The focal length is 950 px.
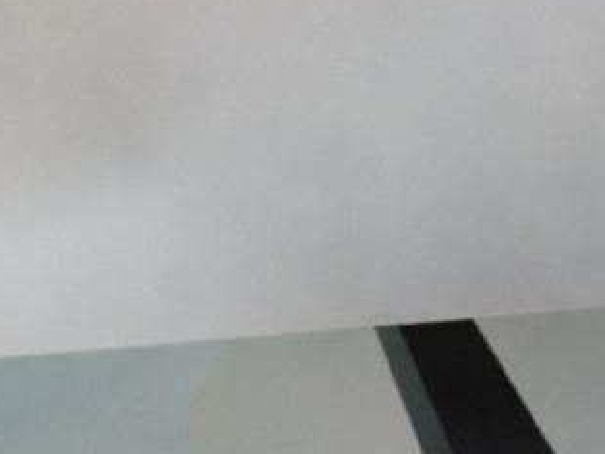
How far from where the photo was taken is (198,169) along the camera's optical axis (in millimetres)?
299

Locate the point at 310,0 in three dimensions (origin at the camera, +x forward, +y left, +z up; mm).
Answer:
(284, -2, 67)

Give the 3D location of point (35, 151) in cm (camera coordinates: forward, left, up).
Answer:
(29.1, 8.4, 2.4)

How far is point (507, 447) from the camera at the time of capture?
42.5cm

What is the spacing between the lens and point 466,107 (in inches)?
11.87

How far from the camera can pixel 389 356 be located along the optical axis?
0.574m

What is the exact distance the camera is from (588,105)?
30.5cm

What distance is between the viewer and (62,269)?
12.06 inches

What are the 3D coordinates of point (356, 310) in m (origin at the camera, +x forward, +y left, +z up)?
(0.323, -0.018, -0.028)

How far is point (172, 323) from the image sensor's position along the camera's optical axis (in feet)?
1.041

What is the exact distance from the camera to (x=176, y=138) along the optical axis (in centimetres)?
29.5

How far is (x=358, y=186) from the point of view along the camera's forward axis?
307 millimetres
